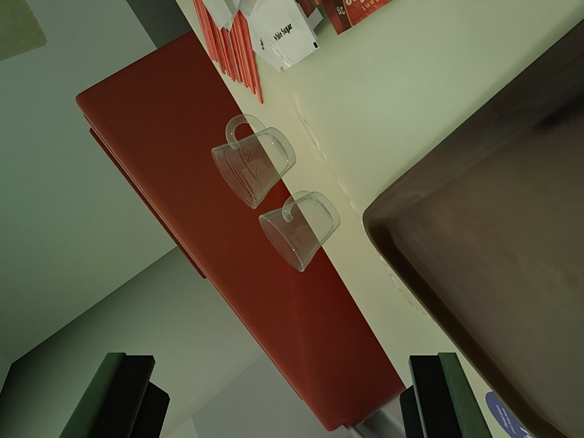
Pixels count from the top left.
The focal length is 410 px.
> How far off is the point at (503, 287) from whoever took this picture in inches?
12.0
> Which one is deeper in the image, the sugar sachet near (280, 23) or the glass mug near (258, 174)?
glass mug
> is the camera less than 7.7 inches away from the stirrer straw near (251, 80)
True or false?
False.
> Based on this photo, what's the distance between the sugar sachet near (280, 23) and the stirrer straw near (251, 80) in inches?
7.1
